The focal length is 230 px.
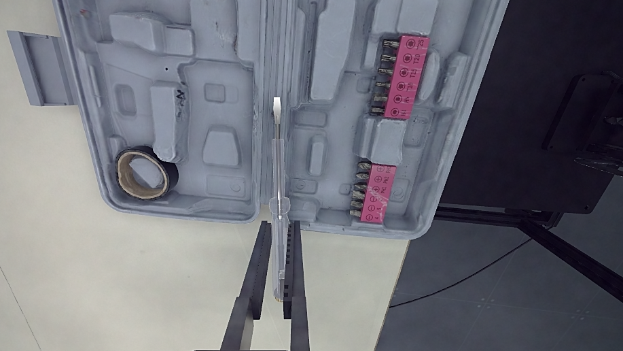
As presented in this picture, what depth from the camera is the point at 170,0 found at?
13.3 centimetres

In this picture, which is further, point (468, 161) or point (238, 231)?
point (468, 161)

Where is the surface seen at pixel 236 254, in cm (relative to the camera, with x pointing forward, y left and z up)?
(21.5, 7.1, -7.4)

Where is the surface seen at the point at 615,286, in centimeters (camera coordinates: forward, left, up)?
(66.3, -79.4, -28.9)

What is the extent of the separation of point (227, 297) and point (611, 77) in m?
0.833

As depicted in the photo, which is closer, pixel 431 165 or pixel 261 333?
pixel 431 165

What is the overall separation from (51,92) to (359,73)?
0.621 feet

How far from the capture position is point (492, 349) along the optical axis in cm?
141.0

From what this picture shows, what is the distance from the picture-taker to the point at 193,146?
169 mm

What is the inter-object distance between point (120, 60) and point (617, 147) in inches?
32.33

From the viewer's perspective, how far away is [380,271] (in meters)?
0.224

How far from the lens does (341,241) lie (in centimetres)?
21.0

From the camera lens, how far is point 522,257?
1.152m

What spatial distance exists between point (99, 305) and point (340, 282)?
10.19 inches

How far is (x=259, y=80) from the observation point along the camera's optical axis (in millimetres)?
135

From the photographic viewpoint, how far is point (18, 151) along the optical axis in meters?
0.172

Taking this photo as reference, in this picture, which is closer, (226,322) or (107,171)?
(107,171)
